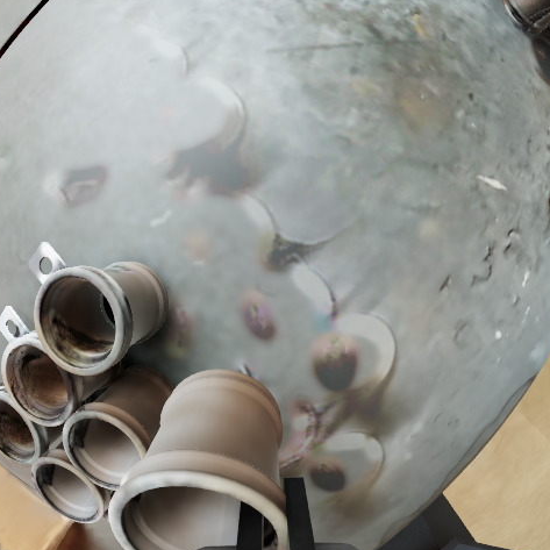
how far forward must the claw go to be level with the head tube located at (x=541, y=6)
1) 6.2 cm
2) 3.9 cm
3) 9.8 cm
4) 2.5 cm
3)
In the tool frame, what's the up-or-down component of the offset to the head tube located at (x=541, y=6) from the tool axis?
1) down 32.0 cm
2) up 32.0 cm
2)
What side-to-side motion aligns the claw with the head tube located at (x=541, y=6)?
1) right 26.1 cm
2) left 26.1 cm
1)
